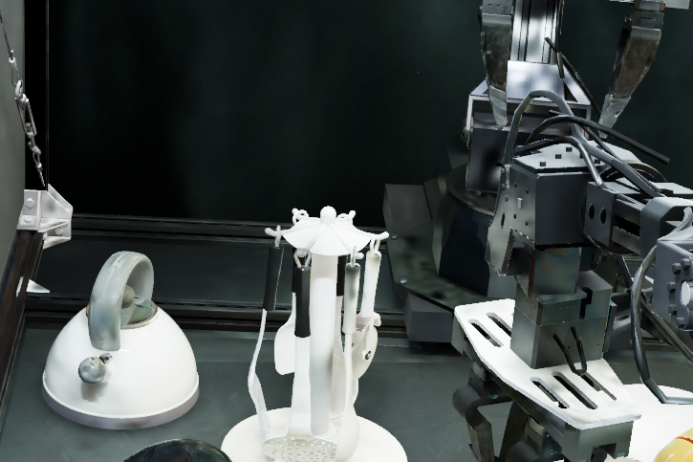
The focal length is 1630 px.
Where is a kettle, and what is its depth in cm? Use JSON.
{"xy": [88, 349], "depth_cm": 125.3}
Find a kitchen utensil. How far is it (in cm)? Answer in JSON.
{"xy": [302, 321], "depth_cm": 110.9}
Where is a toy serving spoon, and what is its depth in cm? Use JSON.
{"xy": [348, 441], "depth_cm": 114.1}
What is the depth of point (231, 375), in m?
1.34
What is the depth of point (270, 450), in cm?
115.7
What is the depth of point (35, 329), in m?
1.40
